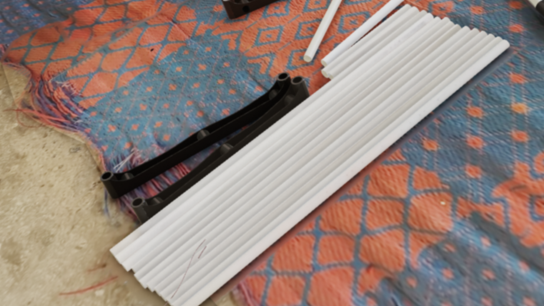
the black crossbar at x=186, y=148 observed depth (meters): 1.32
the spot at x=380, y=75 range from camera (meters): 1.32
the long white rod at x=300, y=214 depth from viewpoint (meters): 1.16
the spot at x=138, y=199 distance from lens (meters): 1.24
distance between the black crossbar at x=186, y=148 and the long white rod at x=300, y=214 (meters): 0.23
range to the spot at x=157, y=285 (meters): 1.15
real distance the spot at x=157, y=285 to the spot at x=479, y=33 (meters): 0.56
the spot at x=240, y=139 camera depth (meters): 1.31
